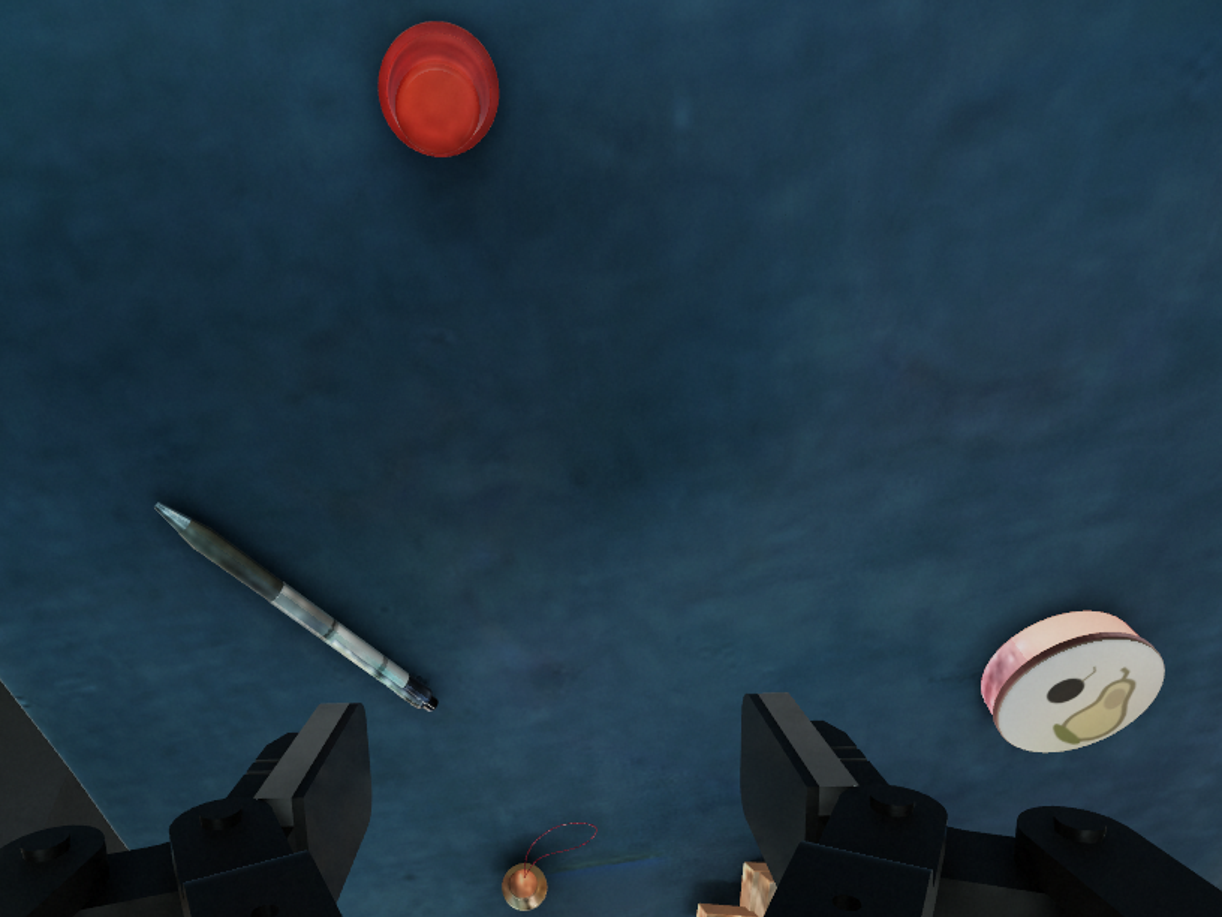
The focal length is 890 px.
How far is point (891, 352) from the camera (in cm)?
31.0
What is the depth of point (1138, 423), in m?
0.34
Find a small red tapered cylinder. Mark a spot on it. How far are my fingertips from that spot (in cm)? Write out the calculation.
Where the fingertips would meet: pixel (553, 753), depth ≈ 15.2 cm
Small red tapered cylinder: pixel (447, 110), depth ≈ 23.1 cm
Ahead = object depth - fingertip depth = 23.1 - 15.2 = 7.9 cm
Right of the fingertips ≈ -2.5 cm
Down from the fingertips ≈ -15.0 cm
Distance = √(ahead² + right² + down²) = √(7.9² + (-2.5)² + (-15.0)²) = 17.1 cm
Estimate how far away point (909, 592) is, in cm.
37.9
